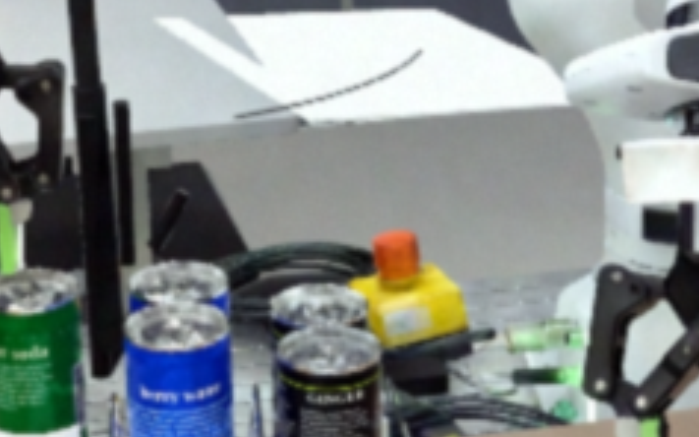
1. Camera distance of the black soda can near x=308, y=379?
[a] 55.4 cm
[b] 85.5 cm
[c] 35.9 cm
[b]
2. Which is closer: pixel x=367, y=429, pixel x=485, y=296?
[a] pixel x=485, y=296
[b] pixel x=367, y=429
[b]
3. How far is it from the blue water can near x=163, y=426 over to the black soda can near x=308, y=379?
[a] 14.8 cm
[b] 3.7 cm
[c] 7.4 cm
[c]
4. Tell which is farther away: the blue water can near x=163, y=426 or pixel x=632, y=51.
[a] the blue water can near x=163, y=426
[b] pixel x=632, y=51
[a]
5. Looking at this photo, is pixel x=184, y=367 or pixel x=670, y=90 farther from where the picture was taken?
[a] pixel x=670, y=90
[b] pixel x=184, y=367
[b]
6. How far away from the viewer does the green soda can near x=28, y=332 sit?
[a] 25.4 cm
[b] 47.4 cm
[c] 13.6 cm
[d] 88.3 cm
[d]
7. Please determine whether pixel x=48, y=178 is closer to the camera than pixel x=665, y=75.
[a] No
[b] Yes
[a]
